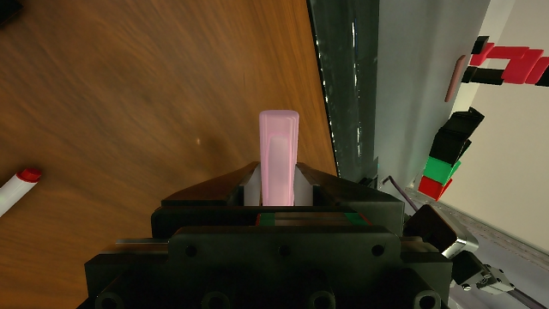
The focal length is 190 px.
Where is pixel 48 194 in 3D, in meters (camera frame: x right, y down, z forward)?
(-0.152, 0.027, 0.129)

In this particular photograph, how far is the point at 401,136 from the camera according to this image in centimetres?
48.2

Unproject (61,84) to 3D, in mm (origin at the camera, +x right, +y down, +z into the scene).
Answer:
(-125, -41, 113)

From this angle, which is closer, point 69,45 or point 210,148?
point 69,45

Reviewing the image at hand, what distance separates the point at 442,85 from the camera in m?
0.51

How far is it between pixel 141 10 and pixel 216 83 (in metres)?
0.06

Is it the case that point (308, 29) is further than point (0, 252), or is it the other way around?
point (308, 29)

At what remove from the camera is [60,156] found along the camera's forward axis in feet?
0.41

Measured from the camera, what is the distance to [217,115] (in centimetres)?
17.8

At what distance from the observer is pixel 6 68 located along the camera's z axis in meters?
0.10

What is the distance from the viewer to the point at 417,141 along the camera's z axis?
0.59 meters

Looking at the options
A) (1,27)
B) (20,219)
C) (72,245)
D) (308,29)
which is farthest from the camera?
(308,29)

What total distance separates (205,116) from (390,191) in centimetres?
67.1

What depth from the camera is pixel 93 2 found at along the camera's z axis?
0.11 m

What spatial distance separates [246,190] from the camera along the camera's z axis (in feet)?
0.26

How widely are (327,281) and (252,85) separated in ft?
0.59

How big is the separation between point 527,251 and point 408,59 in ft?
2.17
